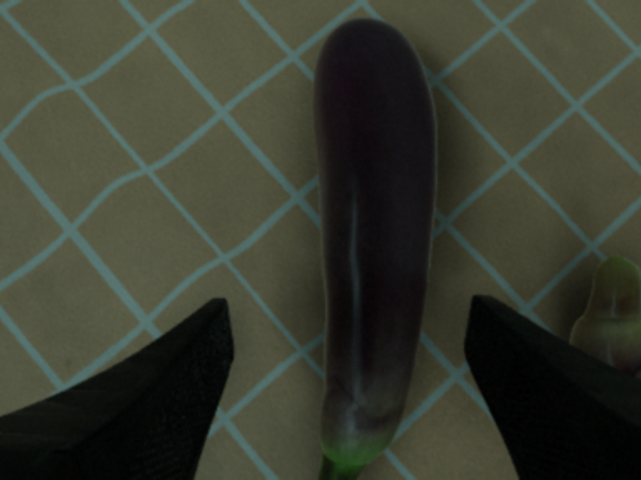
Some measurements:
**Question:** How far forward, along the gripper's axis, is the purple eggplant at (396,195) from the tips of the jaws? Reply in plain English.
**Answer:** The axial distance from the jaws to the purple eggplant at (396,195) is 7mm.

**Question:** If the gripper were to line up with the purple eggplant at (396,195), would it shift left or right? Reply in plain English.
**Answer:** Relative to the end effector, the purple eggplant at (396,195) falls on the right.

**Question:** lateral offset of the surface at (171,202) from the end effector's fingertips. Reply in plain English.
**Answer:** Taken left-right from the claw, the surface at (171,202) is located 72mm to the left.

**Question:** What lateral and vertical jog brings the TCP onto the line toward the surface at (438,10)? Reply in plain English.
**Answer:** For the TCP to aim directly at the surface at (438,10), the required in-plane correction is 40mm to the right and 101mm up.

**Question:** The surface at (438,10): how far in front of the fingers, along the direction the hand points? Reply in plain English.
**Answer:** The forward distance from the fingertips along the approach axis to the surface at (438,10) is 90mm.

**Question:** How far does the hand need to go straight ahead to be even with the surface at (171,202)? Reply in plain English.
**Answer:** Along where the gripper points, the separation between its tips and the surface at (171,202) is 42mm.

